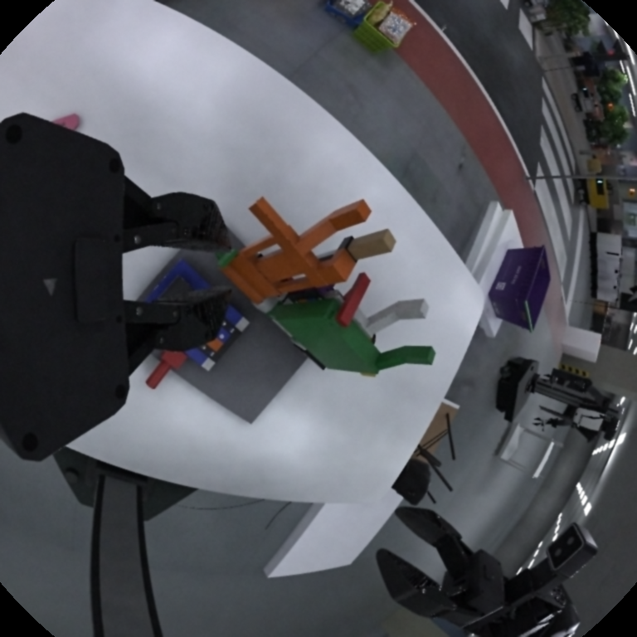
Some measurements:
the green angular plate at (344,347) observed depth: 271 mm
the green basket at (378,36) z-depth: 979 mm
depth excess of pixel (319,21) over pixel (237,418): 569 mm
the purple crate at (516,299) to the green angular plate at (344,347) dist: 1881 mm
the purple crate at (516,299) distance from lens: 1607 mm
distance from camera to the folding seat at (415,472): 1463 mm
